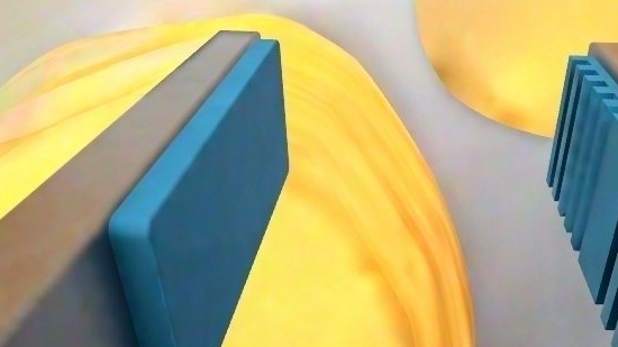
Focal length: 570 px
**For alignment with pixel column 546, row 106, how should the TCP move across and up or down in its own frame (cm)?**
right 4.2, down 3.7

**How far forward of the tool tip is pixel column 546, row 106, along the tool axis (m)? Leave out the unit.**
0.094

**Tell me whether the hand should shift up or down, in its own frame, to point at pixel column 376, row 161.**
down

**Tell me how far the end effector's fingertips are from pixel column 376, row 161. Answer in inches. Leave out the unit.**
2.0

